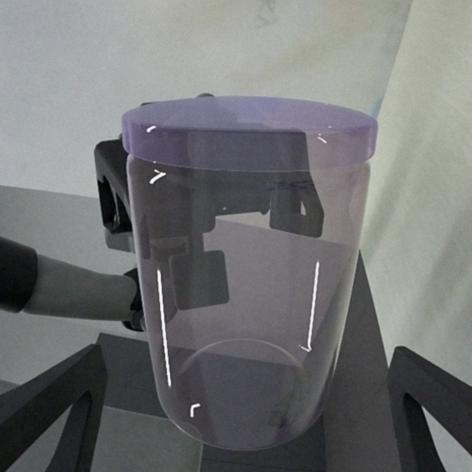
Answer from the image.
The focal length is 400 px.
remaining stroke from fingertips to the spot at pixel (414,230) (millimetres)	285
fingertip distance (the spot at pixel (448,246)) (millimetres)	285
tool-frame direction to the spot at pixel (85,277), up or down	down
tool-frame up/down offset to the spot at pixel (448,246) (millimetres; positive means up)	-58
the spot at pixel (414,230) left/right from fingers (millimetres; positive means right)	181
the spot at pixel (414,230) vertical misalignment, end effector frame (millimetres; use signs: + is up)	-76
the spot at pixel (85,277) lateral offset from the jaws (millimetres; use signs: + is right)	-208
